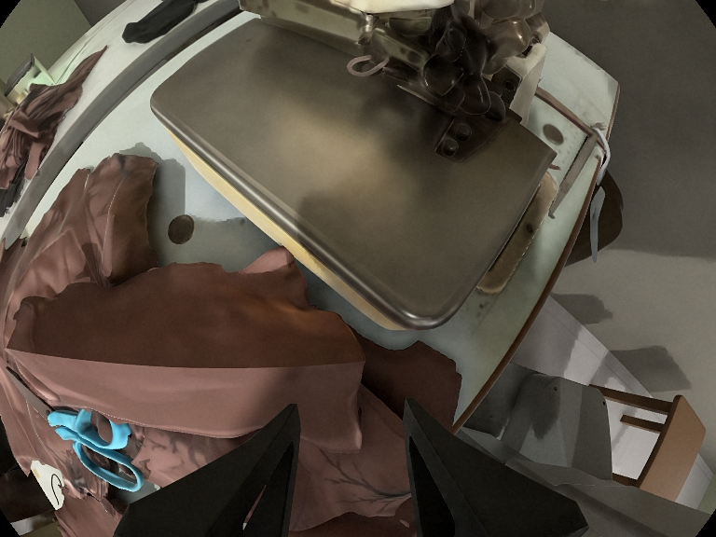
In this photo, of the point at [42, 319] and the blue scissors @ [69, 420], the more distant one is the blue scissors @ [69, 420].
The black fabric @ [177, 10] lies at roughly 12 inches from the camera.
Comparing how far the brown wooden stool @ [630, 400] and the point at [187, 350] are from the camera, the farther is the brown wooden stool @ [630, 400].
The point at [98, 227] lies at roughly 6 inches from the camera.
